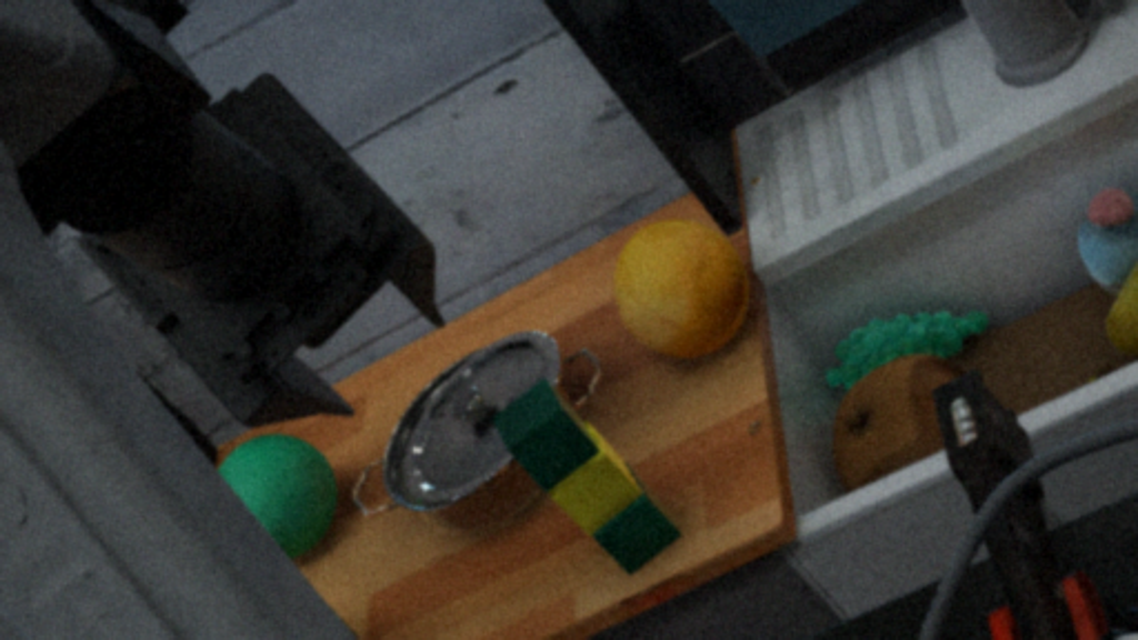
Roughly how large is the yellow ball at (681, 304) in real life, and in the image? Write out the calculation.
Actual span ~ 6.3 cm
Opposite edges: (681, 220), (681, 357)
Span in the image = 357 - 220 = 137 px
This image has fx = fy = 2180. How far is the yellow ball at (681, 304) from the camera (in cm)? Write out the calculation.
Distance = focal length * actual span / span in the image = 2180 * 6.3 / 137 = 100.2 cm
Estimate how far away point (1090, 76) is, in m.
0.984
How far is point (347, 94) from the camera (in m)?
1.069
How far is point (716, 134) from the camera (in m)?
1.097
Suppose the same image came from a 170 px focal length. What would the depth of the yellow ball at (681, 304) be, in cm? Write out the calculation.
Distance = focal length * actual span / span in the image = 170 * 6.3 / 137 = 7.8 cm
